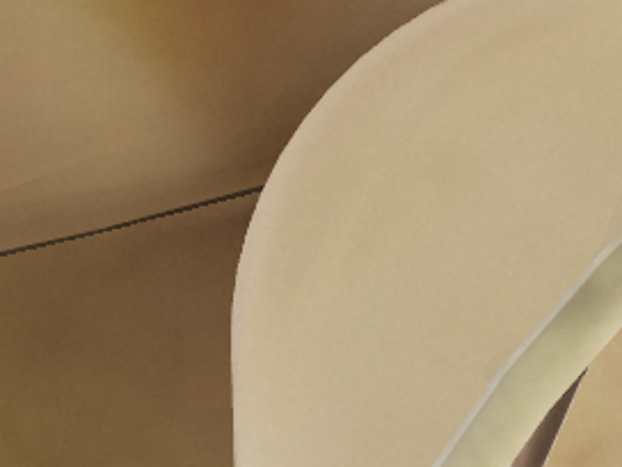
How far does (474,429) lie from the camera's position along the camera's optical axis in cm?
8.3

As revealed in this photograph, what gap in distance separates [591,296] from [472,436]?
1.0 cm

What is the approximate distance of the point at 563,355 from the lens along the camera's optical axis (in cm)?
8.1

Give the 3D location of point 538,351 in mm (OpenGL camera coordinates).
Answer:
(13, -7, -82)

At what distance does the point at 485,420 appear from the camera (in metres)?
0.082

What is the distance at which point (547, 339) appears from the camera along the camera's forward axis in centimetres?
8.2

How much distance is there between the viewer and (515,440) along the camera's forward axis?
8.2 centimetres

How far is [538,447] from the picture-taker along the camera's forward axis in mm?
244

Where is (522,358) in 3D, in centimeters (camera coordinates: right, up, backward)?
(1.2, -0.7, -8.3)

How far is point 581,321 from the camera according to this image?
0.081 m

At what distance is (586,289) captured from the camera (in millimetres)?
82

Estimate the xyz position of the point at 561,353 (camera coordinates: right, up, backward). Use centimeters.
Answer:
(1.4, -0.7, -8.1)

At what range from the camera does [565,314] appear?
0.082 m
